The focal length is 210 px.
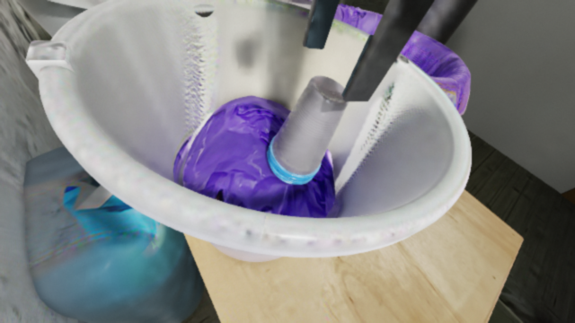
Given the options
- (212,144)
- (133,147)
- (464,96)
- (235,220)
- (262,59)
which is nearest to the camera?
(235,220)

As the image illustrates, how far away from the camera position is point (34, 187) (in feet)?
1.064

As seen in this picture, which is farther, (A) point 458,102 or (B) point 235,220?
(A) point 458,102

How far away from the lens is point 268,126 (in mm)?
302

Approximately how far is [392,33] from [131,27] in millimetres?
206

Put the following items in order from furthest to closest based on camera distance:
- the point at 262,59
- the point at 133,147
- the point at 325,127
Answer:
the point at 262,59
the point at 325,127
the point at 133,147

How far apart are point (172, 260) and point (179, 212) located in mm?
406

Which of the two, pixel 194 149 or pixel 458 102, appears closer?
pixel 194 149

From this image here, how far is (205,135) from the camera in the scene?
0.975ft

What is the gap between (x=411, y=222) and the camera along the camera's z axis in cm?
9.5

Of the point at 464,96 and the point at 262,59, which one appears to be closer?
the point at 262,59

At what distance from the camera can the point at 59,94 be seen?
0.096 m

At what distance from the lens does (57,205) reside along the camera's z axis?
1.031 feet

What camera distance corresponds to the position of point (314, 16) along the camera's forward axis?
0.183 meters

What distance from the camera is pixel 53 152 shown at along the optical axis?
37.4cm

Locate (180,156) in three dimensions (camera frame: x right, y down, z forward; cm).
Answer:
(-14.1, -0.7, 27.7)

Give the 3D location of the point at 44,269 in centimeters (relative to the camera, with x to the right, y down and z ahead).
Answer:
(-31.4, 14.0, 27.2)

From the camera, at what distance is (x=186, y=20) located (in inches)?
8.98

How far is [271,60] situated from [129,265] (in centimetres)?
36.8

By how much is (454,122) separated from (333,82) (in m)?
0.108

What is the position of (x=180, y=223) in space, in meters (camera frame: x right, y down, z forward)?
(-0.039, 0.023, 0.077)

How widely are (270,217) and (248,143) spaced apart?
0.207 metres

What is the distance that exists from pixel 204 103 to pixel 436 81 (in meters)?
0.325
